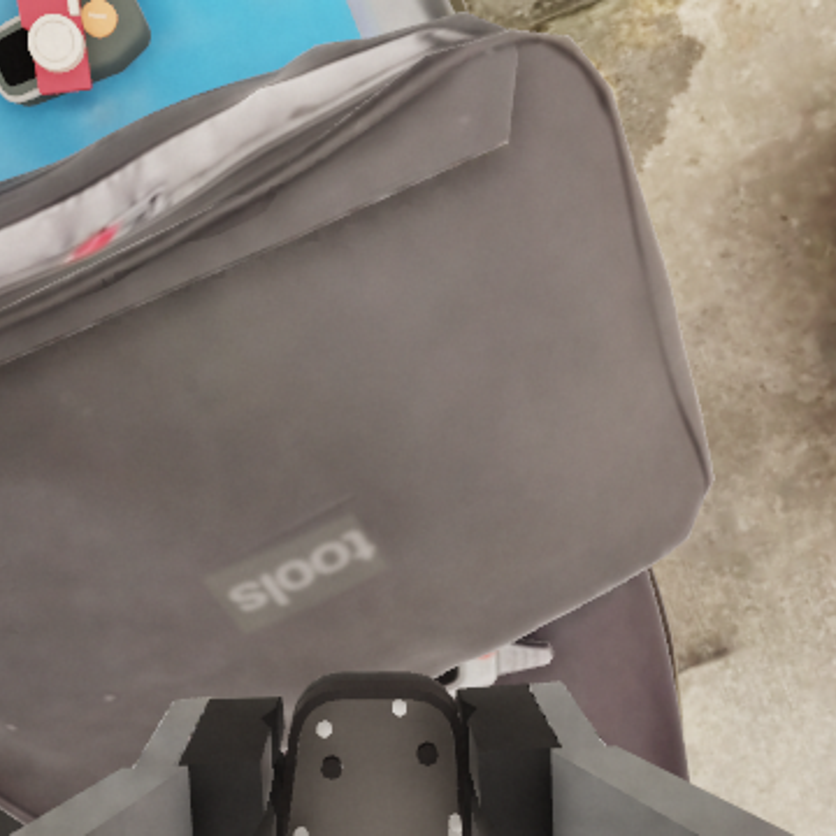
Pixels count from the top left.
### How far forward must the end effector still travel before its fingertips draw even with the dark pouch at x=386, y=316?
0.044 m.

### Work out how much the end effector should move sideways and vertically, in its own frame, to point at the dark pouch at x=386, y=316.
Right: 0.004 m, up: 0.065 m.

